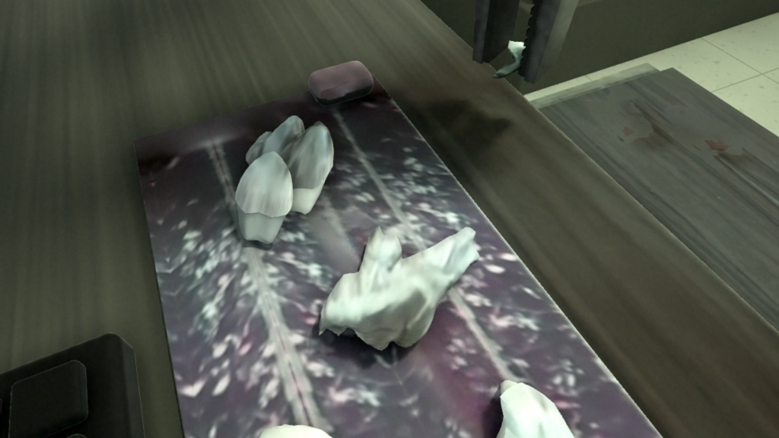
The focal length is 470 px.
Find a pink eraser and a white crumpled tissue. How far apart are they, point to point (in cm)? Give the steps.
Pink eraser: pixel (330, 87), depth ≈ 21.7 cm
White crumpled tissue: pixel (406, 285), depth ≈ 15.2 cm
Difference across the image ≈ 8.9 cm
Depth difference = 21.7 − 15.2 = 6.5 cm
Total distance = √(difference across the image² + depth difference²) = √(8.9² + 6.5²) = 11.0 cm
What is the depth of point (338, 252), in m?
0.172
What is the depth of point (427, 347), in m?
0.147
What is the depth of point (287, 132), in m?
0.192
